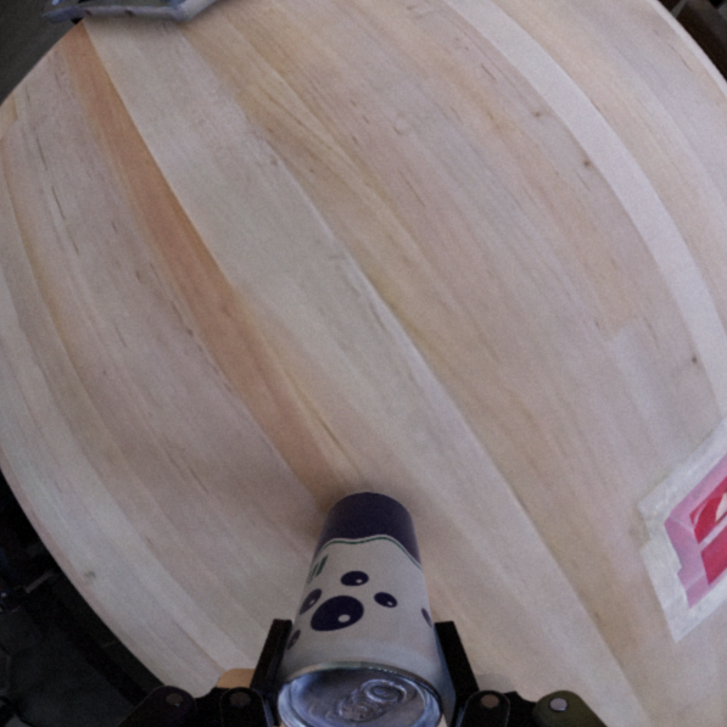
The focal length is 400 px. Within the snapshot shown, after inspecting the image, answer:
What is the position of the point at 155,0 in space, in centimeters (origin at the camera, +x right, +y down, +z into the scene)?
(-16.7, -28.4, 18.8)

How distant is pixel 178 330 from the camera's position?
0.23 metres

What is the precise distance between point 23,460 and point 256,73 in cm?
35.4

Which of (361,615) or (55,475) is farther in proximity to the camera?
(55,475)

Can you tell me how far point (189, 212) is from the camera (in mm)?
221

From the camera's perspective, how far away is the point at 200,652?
0.815ft

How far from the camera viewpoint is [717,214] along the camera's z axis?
19.8 cm

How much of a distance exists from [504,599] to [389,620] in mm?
177

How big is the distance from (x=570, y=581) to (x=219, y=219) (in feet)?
1.10

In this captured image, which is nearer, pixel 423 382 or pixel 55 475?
pixel 423 382

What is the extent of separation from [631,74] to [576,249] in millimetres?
165

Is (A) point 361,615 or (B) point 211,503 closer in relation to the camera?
(A) point 361,615

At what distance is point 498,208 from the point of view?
21.0cm

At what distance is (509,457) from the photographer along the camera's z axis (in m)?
0.22

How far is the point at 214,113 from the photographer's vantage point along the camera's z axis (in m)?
0.21

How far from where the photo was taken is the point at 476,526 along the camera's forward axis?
0.23 metres

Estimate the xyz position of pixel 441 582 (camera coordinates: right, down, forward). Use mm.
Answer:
(50, 144, 231)
